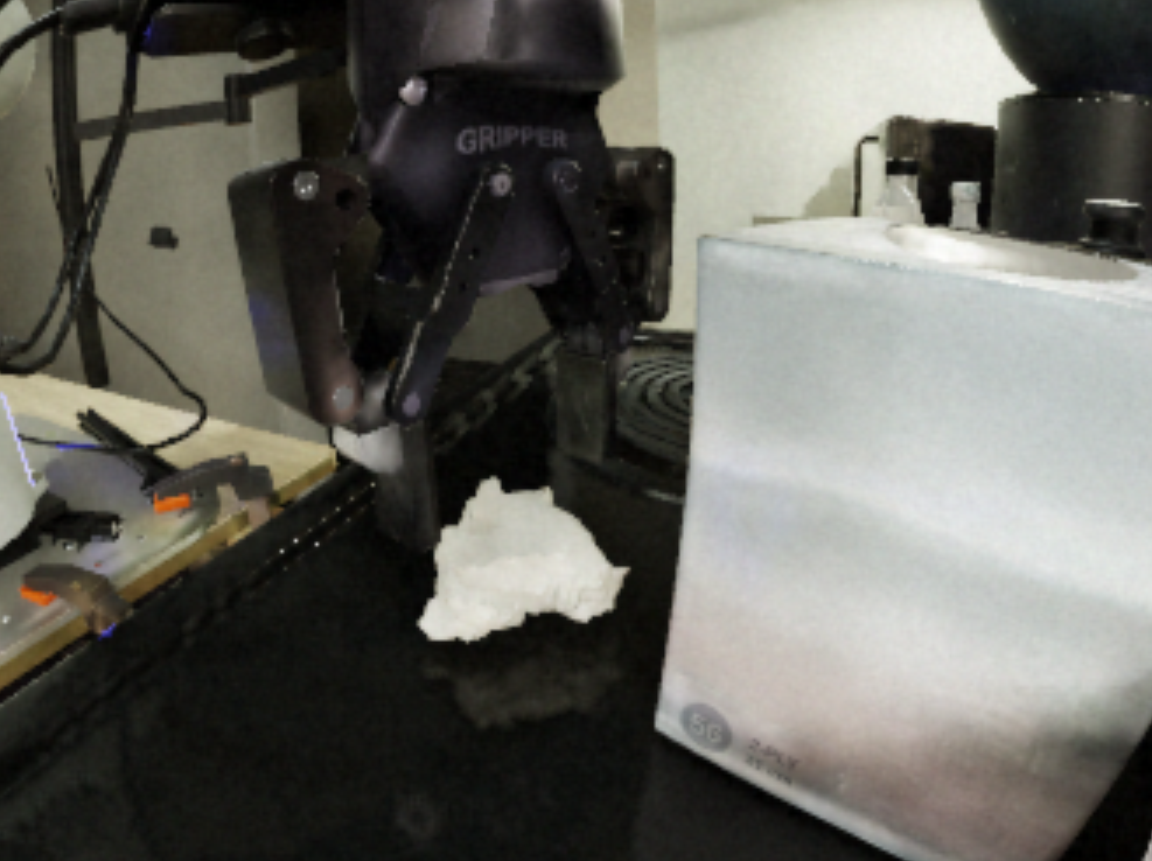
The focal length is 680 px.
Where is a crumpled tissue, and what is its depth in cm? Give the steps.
Position in the image: (554, 554)
Edge pixels: (434, 553), (619, 587)
Size in the image = sqrt((619 - 434)^2 + (587 - 553)^2) = 188 px
Actual size ≈ 6.0 cm
Distance from the camera = focal length * actual size / size in the image = 680 * 6.0 / 188 = 21.7 cm
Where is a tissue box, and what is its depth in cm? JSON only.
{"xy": [943, 558], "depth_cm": 10.0}
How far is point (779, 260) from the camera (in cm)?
11.4
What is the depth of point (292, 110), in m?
1.842
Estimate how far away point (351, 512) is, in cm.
28.8
